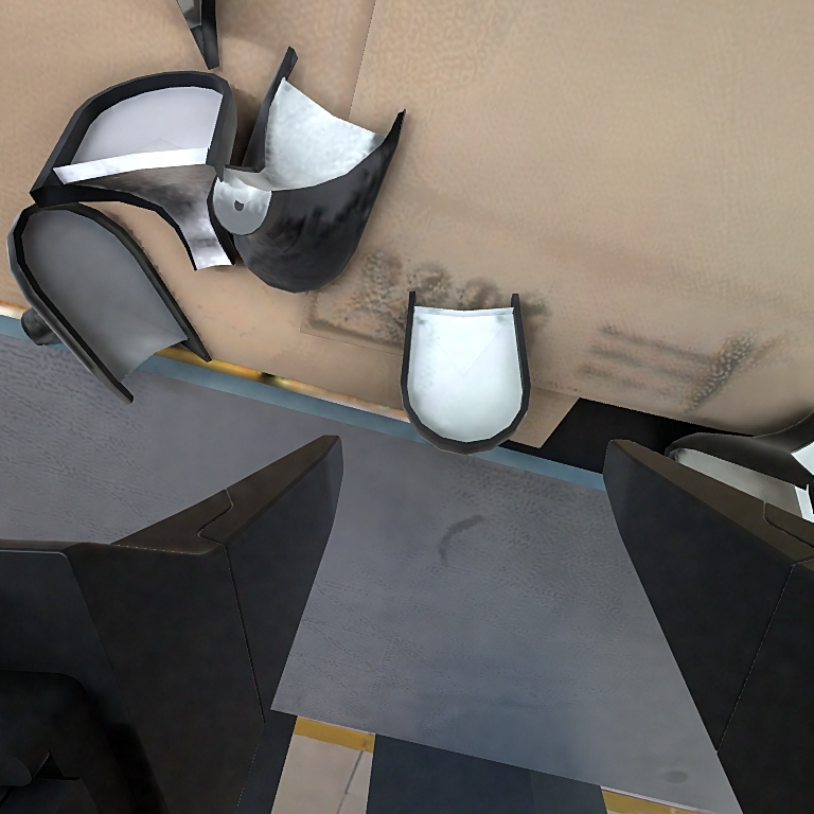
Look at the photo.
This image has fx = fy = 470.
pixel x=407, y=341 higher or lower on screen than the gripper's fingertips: higher
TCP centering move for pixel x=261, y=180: 57mm to the left, 61mm up
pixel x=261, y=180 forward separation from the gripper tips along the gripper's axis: 39mm
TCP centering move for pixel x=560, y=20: 23mm to the right, 102mm up
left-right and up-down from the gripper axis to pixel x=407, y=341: 19mm to the left, 12mm up
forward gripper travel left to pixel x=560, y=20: 71mm
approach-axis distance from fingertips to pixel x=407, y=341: 54mm
